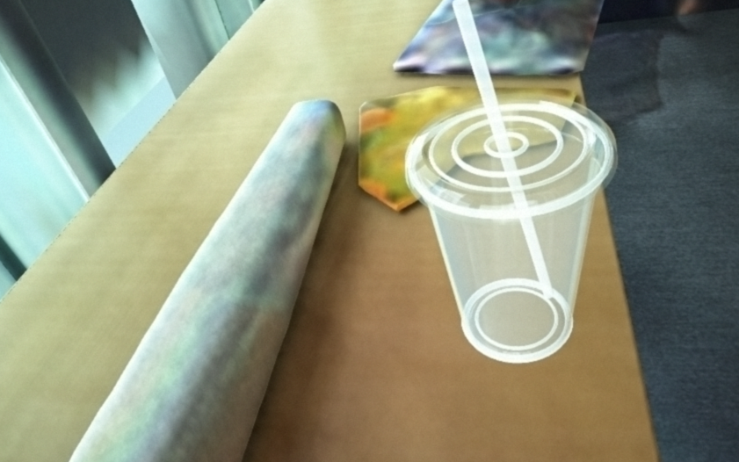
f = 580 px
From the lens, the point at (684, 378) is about 1049 mm away.
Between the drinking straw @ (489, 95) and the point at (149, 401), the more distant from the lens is the point at (149, 401).
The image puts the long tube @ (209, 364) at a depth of 301 mm.
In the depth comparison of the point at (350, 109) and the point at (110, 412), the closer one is the point at (110, 412).
